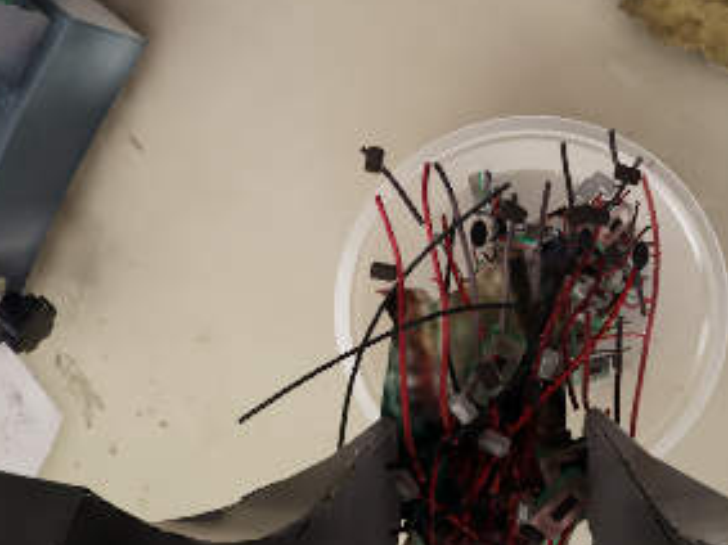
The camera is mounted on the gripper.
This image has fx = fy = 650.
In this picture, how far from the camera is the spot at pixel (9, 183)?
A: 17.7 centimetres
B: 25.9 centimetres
B: 25.9 centimetres
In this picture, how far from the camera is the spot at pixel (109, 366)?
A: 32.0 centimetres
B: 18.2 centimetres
A: 32.0 centimetres
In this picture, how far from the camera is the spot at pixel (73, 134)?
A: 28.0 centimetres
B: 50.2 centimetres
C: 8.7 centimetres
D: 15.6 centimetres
A: 28.0 centimetres
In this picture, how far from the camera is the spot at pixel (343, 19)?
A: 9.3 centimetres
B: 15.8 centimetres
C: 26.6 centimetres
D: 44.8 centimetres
C: 26.6 centimetres
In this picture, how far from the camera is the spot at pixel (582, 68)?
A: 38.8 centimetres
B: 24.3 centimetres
B: 24.3 centimetres
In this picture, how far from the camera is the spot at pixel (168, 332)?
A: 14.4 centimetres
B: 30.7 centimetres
B: 30.7 centimetres
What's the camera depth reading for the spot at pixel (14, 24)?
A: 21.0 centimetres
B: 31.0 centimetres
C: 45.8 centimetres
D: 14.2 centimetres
A: 21.0 centimetres
